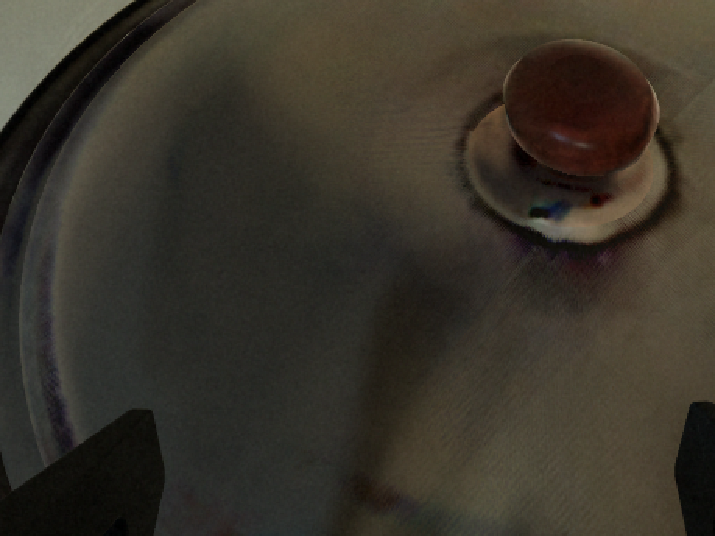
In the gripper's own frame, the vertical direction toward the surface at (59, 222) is down.
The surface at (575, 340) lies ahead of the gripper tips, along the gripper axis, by 2.8 inches.
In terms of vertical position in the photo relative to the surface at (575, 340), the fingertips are further down.
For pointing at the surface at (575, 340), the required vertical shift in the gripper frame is down.
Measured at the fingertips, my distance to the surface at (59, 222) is 6.3 inches.
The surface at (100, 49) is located 9.2 inches from the end effector's fingertips.
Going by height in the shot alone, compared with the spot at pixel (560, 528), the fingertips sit higher.
